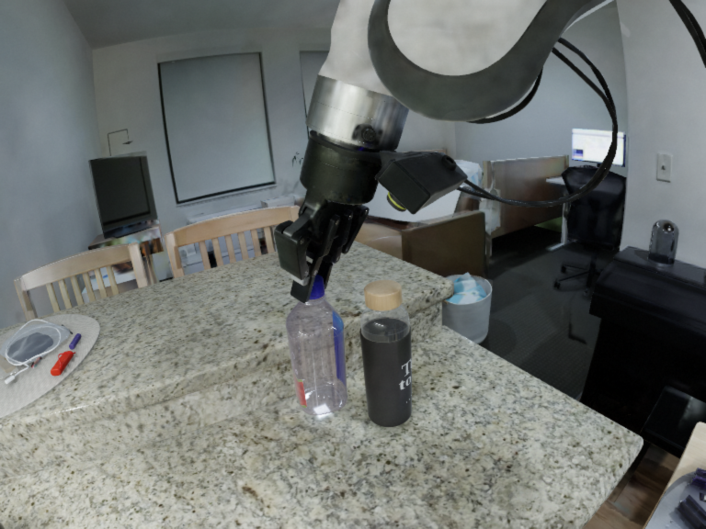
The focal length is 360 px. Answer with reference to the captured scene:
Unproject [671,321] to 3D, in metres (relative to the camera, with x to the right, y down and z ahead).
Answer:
(1.138, 0.205, 0.935)

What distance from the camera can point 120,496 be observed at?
0.387 metres

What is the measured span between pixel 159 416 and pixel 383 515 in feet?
1.246

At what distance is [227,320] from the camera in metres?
0.664

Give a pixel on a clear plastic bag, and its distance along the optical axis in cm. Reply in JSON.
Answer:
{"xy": [40, 343], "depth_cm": 55.2}

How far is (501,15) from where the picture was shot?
0.130m

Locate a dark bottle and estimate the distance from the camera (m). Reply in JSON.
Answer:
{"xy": [394, 407], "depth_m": 0.507}

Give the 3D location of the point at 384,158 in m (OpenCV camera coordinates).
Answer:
(0.025, -0.083, 0.276)

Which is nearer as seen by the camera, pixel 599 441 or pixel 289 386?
pixel 599 441

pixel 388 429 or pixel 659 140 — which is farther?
pixel 659 140

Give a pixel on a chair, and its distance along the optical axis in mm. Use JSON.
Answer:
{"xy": [72, 264], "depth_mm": 916}

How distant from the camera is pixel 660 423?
782 mm

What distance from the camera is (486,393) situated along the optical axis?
0.569 m

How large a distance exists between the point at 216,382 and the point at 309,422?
164 mm

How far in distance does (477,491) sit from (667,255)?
4.412 ft

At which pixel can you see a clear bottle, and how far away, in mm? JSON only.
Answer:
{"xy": [316, 318], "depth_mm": 394}

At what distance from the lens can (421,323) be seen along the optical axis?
733 mm

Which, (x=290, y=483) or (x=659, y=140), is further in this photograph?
(x=659, y=140)

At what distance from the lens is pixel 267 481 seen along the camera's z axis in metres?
0.438

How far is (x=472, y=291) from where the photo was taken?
6.997 ft

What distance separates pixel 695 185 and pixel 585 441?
55.76 inches
